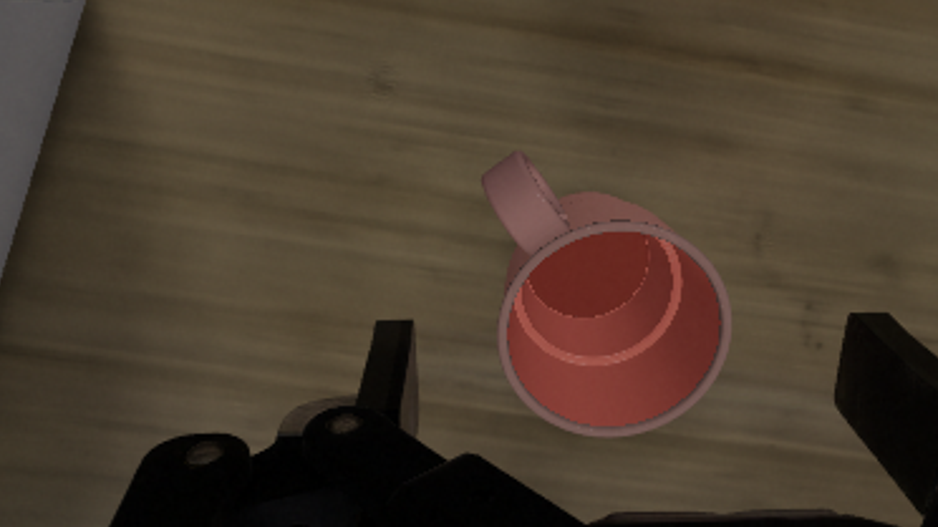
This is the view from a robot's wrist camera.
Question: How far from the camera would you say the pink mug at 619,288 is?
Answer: 27.3 cm.

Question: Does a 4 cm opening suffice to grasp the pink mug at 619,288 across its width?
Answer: No.

